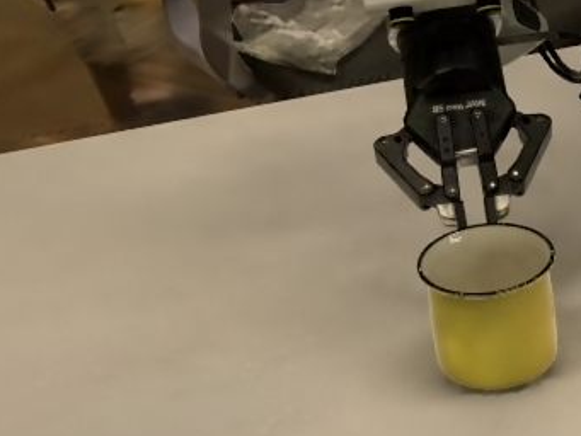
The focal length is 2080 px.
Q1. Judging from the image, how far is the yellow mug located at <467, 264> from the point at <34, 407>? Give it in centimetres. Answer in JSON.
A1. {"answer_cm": 33}

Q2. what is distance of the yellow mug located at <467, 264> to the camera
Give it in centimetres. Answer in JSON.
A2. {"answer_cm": 149}

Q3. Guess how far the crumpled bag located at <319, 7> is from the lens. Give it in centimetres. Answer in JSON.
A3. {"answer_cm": 288}

